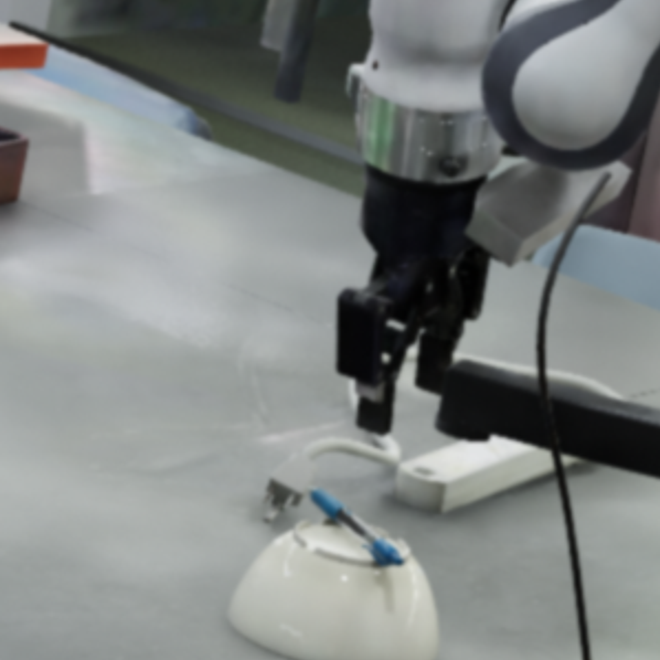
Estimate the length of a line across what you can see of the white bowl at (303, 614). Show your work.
Actual size ~ 12.1 cm
Opposite edges: (240, 580), (436, 612)
Size in pixels = sqrt((436 - 240)**2 + (612 - 580)**2) = 199 px
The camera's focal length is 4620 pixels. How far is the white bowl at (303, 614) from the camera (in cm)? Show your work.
Distance = focal length * actual size / size in pixels = 4620 * 12.1 / 199 = 280.9 cm
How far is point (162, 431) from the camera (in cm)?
315.3
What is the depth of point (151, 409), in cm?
319.7
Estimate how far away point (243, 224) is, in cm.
373.6
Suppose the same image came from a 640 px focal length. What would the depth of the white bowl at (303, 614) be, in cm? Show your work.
Distance = focal length * actual size / size in pixels = 640 * 12.1 / 199 = 38.9 cm
